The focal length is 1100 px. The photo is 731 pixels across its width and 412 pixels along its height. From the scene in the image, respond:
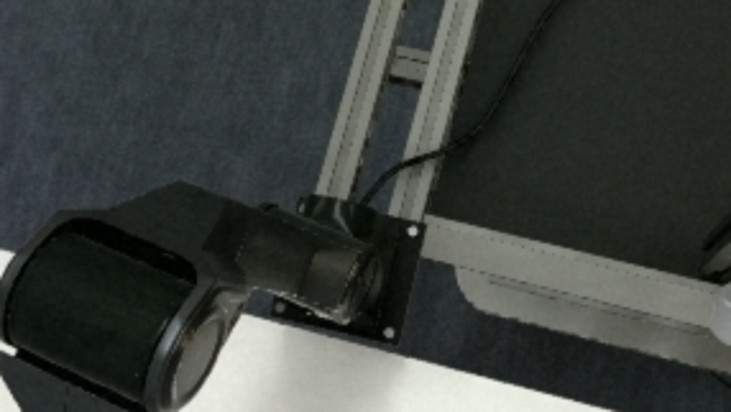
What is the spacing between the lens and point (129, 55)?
1921 millimetres

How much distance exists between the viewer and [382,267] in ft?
3.03

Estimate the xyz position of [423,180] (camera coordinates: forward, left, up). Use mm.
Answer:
(966, -51, 23)

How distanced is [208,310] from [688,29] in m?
0.62

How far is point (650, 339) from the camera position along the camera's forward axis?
1227mm

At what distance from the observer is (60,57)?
76.39 inches

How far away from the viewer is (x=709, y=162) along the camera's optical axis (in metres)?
0.95

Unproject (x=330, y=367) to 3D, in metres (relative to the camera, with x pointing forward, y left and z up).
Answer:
(1.008, 0.030, -0.146)

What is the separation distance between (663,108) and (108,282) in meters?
0.61

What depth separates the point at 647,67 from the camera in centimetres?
97.7

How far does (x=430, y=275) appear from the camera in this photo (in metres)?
1.77

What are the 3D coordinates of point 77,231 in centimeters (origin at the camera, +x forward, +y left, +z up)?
(55.6, 14.2, -1.2)

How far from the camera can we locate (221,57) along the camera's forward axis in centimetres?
189.3

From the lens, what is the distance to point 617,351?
1.70 metres
